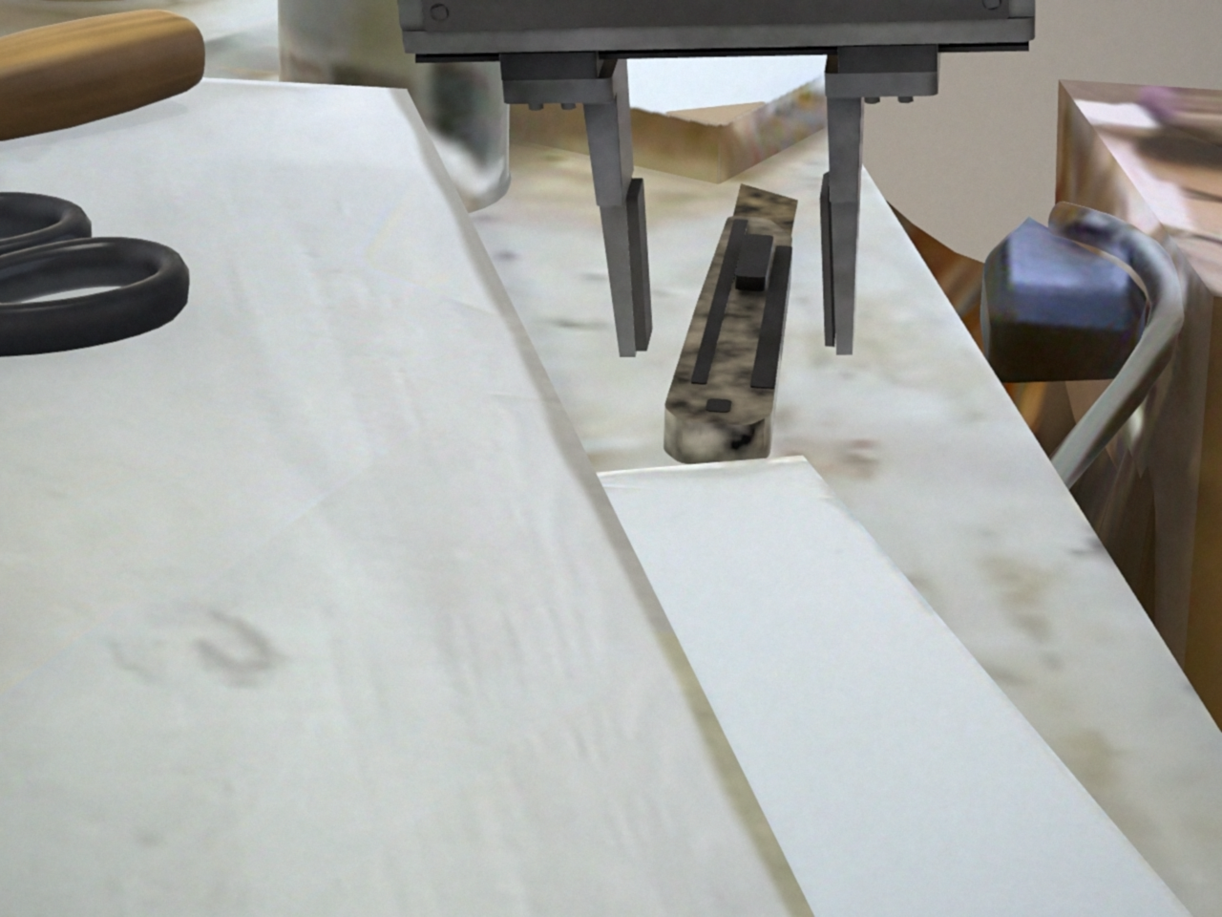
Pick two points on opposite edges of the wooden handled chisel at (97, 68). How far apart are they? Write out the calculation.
Actual size ≈ 2.7 cm
Opposite edges: (87, 18), (107, 117)
Apparent size = √((107 - 87)² + (117 - 18)²) = 101 px
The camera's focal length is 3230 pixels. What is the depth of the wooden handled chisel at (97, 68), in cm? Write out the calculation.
Distance from the camera = focal length · actual size / apparent size = 3230 · 2.7 / 101 = 86.3 cm
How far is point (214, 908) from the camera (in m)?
0.484
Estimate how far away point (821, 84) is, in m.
1.008
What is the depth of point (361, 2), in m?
0.899
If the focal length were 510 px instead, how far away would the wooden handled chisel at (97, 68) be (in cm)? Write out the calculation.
Distance from the camera = focal length · actual size / apparent size = 510 · 2.7 / 101 = 13.6 cm
